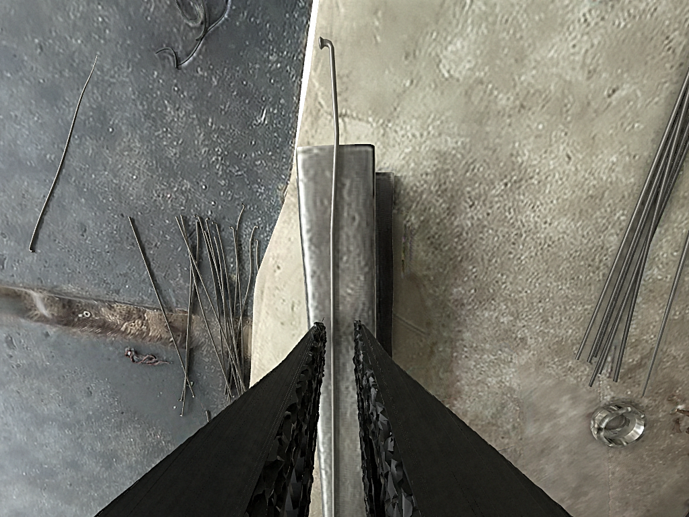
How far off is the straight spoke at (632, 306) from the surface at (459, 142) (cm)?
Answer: The distance is about 17.3 cm.
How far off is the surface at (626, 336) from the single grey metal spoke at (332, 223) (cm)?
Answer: The distance is about 23.4 cm.
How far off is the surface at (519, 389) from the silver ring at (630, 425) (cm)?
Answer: The distance is about 9.5 cm.
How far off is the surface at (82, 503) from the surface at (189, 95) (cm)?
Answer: The distance is about 66.7 cm.
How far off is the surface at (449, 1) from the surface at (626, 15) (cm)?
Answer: The distance is about 10.4 cm.
